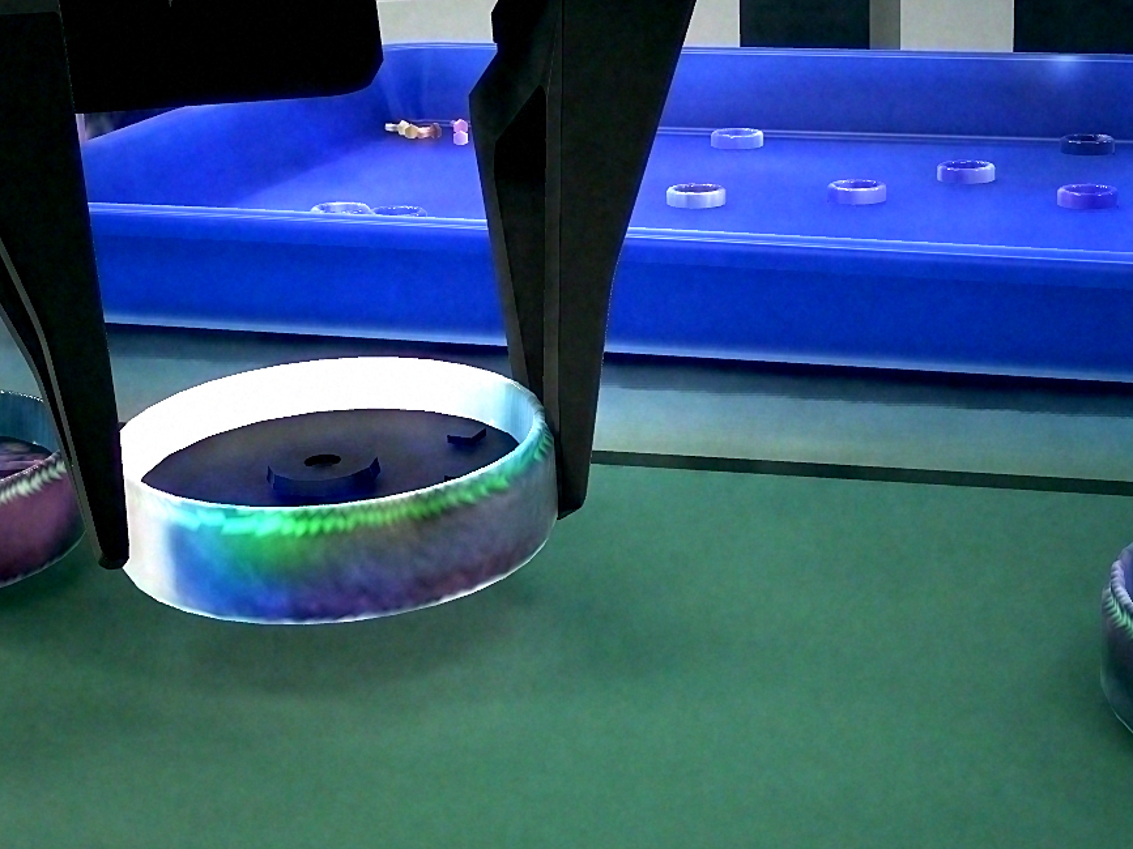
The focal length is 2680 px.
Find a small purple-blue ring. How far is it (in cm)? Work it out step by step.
Location: (1103, 195)
Opposite edges: (1057, 196), (1118, 196)
Apparent span = 1118 - 1057 = 61 px
Physical span ~ 1.4 cm
Depth = focal length * physical span / apparent span = 2680 * 1.4 / 61 = 61.5 cm
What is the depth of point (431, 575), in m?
0.359
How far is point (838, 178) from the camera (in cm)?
66.3
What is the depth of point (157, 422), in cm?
39.5
